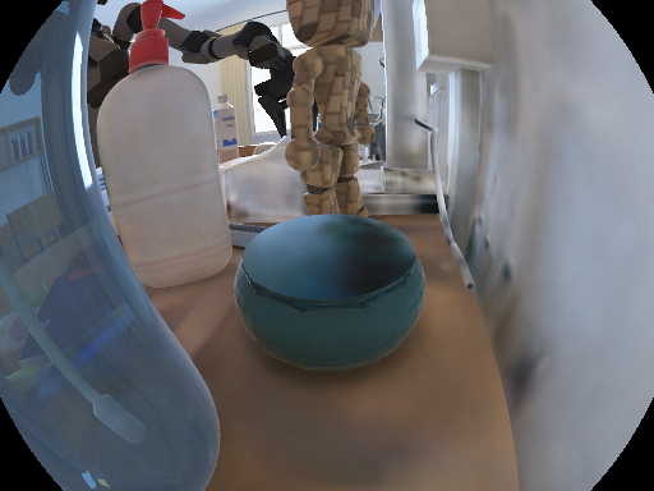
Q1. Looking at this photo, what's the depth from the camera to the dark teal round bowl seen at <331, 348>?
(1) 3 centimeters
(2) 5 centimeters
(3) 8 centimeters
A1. 3

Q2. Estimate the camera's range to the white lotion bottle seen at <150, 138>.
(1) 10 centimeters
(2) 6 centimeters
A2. 1

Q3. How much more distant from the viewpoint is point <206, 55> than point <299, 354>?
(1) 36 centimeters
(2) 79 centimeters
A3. 1

